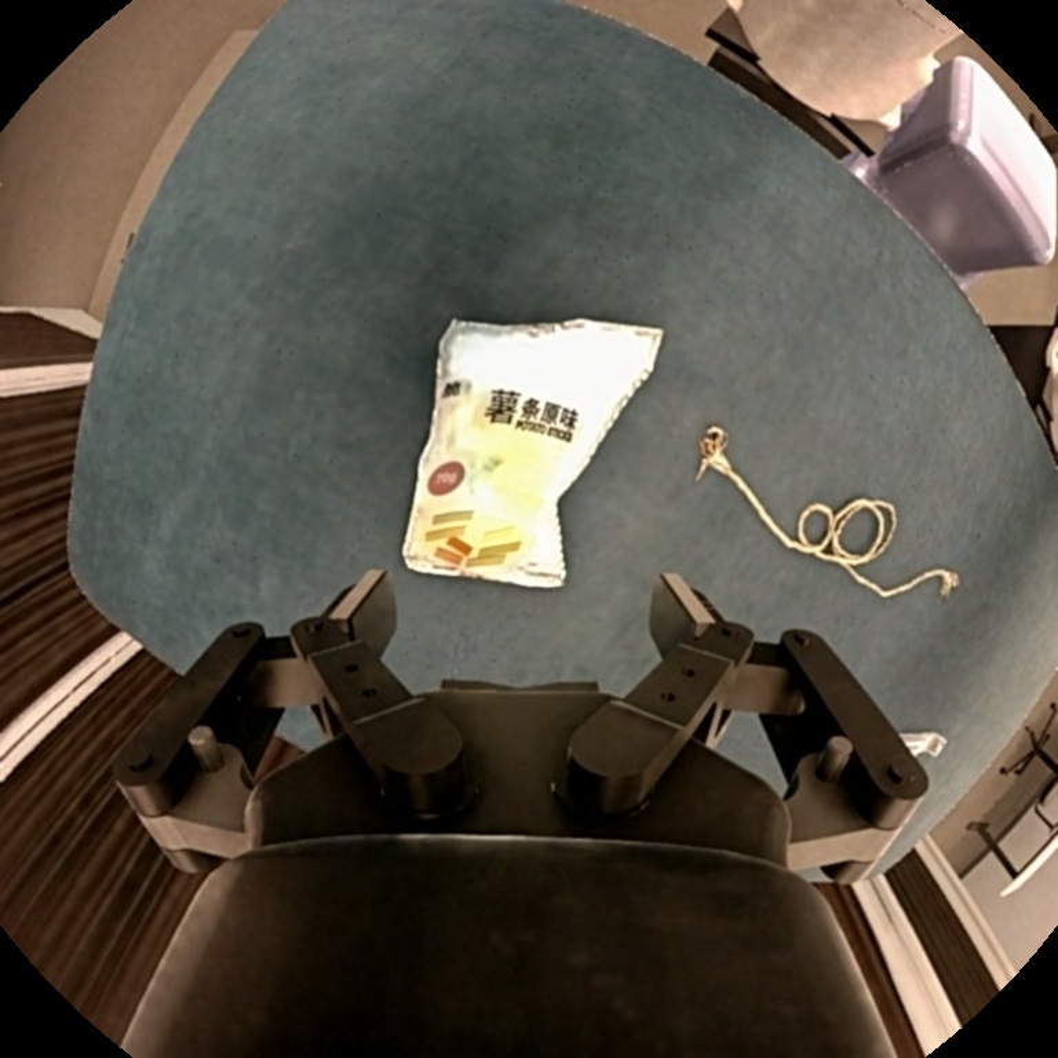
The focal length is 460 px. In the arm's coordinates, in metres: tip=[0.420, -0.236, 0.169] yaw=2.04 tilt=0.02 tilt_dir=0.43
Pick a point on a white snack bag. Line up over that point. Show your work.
White snack bag: at (507, 463)
Where the gripper would land: (526, 507)
Gap right in the image ≈ -0.010 m
Gap up in the image ≈ 0.027 m
Image right, in the arm's axes = (cos(yaw), sin(yaw)) = (cos(2.04), sin(2.04)) = (-0.452, 0.892)
Image up, in the arm's axes = (-sin(yaw), cos(yaw)) = (-0.892, -0.452)
Move = gap right · image right + gap up · image up = -0.010 · (-0.452, 0.892) + 0.027 · (-0.892, -0.452) = (-0.020, -0.021) m
Goal = tip + move = (0.420, -0.236) + (-0.020, -0.021) = (0.400, -0.257) m
Length of the move = √((-0.020)² + (-0.021)²) = 0.029 m
Lined up before moving (within 0.02 m)? 0.029 ≥ 0.02, so no
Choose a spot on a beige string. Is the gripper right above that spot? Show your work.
Beige string: at (717, 460)
Where the gripper would land: (526, 507)
Gap right in the image ≈ 0.131 m
Gap up in the image ≈ 0.026 m
Image right, in the arm's axes = (cos(yaw), sin(yaw)) = (cos(2.04), sin(2.04)) = (-0.452, 0.892)
Image up, in the arm's axes = (-sin(yaw), cos(yaw)) = (-0.892, -0.452)
Move = gap right · image right + gap up · image up = 0.131 · (-0.452, 0.892) + 0.026 · (-0.892, -0.452) = (-0.082, 0.105) m
Goal = tip + move = (0.420, -0.236) + (-0.082, 0.105) = (0.338, -0.131) m
Length of the move = √((-0.082)² + 0.105²) = 0.133 m
Lined up (within 0.02 m)? 0.133 ≥ 0.02, so no
